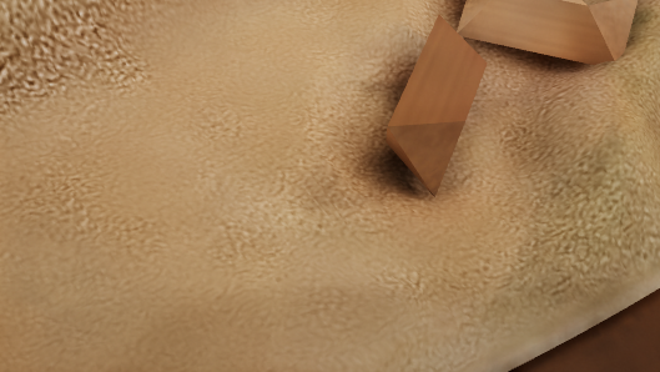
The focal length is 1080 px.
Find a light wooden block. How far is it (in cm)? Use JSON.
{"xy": [605, 26], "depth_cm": 37.5}
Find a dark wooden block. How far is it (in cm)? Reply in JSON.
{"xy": [443, 91], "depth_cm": 33.9}
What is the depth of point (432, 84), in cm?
34.0
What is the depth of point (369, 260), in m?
0.31
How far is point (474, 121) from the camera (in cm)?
36.4
